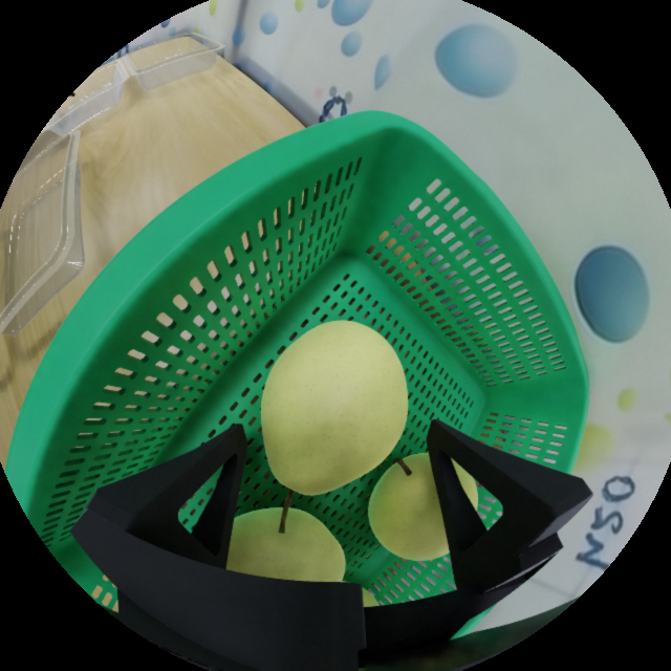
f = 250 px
The spot at pixel (123, 177) and the spot at pixel (154, 390): distance, in cm? Number only.
21.5
I'm trying to tell which is farther from the camera, the yellow pear at (323, 391) or the green plastic basket at (366, 207).
green plastic basket
Checking: how far is the spot at pixel (123, 177) from my camera right now, in cm? Number only.
13.3
I'd like the distance from the camera to the spot at pixel (210, 466). Give it in cm. Number only.
7.2
is the spot at pixel (375, 315) nearer to camera compared to the spot at pixel (279, 567)
No
Okay, the spot at pixel (269, 310) versus the spot at pixel (154, 390): which one's closer to the camera?
spot at pixel (154, 390)
